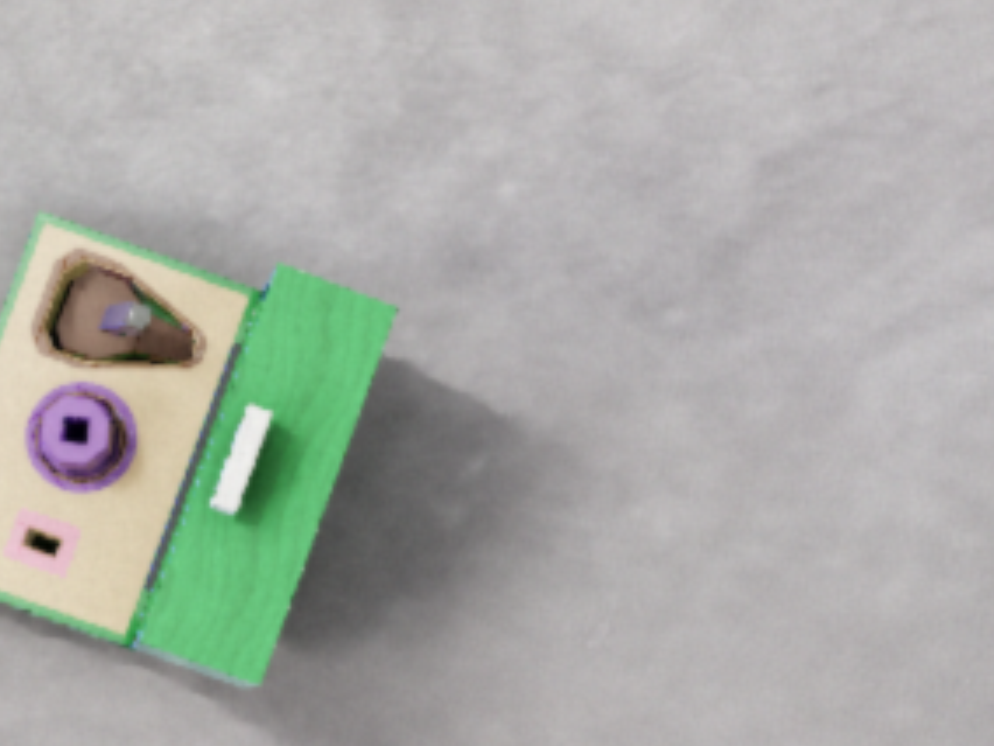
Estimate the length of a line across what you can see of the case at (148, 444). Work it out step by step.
Actual size ≈ 11.7 cm
Edges: (80, 633), (211, 273)
Size in pixels = sqrt((211 - 80)^2 + (633 - 273)^2) = 383 px
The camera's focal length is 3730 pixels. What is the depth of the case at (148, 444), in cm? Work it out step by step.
Depth = focal length * actual size / size in pixels = 3730 * 11.7 / 383 = 113.9 cm
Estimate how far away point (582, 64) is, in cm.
117.9
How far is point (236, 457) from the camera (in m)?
1.051
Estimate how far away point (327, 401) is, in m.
1.072
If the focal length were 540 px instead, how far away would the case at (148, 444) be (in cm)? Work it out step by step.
Depth = focal length * actual size / size in pixels = 540 * 11.7 / 383 = 16.5 cm
